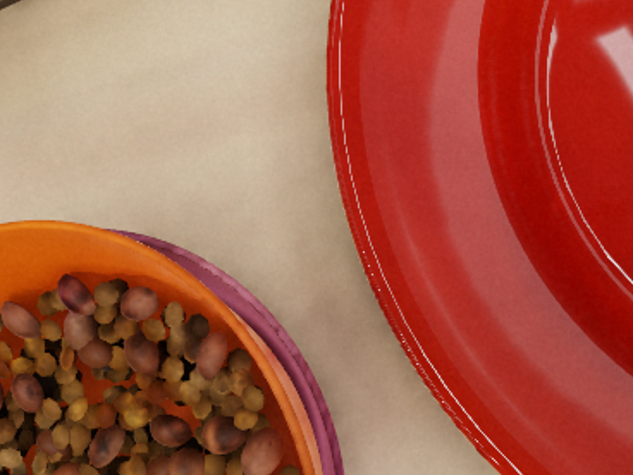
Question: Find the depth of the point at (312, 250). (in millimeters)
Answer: about 210 millimeters

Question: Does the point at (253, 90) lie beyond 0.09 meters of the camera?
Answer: yes

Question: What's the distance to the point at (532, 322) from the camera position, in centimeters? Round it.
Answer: about 18 centimeters

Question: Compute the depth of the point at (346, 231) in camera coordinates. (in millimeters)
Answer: about 209 millimeters

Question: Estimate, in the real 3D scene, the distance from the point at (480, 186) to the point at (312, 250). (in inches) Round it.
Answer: about 2 inches

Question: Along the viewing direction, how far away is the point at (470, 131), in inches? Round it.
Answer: about 7 inches

